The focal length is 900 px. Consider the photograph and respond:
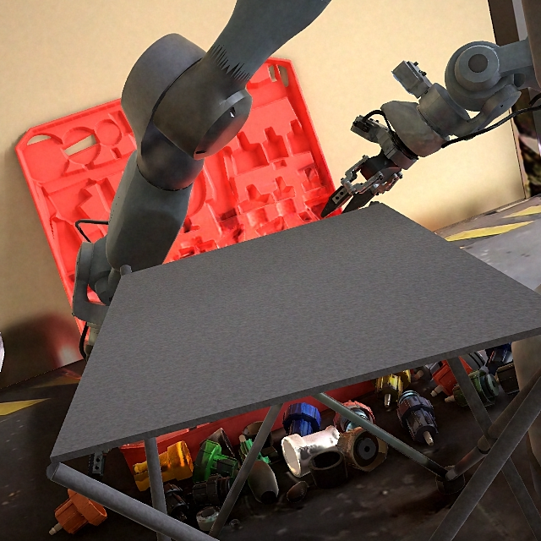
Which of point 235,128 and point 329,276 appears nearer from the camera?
point 329,276

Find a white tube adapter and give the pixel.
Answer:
(308,444)

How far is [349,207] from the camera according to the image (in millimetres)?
1420

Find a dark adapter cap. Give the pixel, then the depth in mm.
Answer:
(421, 411), 1196 mm

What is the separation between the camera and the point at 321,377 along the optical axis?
0.573 m

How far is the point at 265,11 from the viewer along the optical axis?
83.8 cm

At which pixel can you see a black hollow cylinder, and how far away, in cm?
(325, 471), 113.7 cm

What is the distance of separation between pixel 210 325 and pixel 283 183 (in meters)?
1.110

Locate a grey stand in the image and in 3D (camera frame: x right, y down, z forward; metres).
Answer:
(348, 276), at (0.064, 0.005, 0.741)

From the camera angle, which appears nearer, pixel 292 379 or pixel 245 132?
pixel 292 379

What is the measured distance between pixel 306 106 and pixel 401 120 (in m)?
0.551

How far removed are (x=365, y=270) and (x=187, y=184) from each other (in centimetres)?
32.0

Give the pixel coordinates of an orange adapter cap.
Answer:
[72, 508]

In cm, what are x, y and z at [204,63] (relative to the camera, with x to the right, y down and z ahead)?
(-6.4, -19.8, 86.6)

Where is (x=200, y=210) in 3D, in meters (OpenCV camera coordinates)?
(-0.136, -0.118, 1.766)

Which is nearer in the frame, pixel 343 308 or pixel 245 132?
pixel 343 308

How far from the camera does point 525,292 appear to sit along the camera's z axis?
2.010 feet

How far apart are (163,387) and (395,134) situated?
2.581ft

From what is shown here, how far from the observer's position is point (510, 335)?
55.8cm

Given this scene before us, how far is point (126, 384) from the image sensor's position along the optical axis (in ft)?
2.136

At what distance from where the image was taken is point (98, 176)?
1.747 m

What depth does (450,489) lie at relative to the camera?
1050mm
